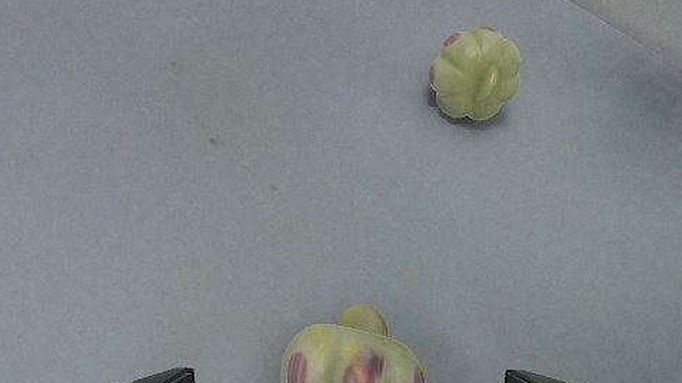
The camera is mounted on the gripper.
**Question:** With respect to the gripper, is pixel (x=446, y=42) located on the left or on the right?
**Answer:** Right

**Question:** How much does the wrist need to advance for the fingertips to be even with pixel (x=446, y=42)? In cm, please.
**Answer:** 25.2 cm

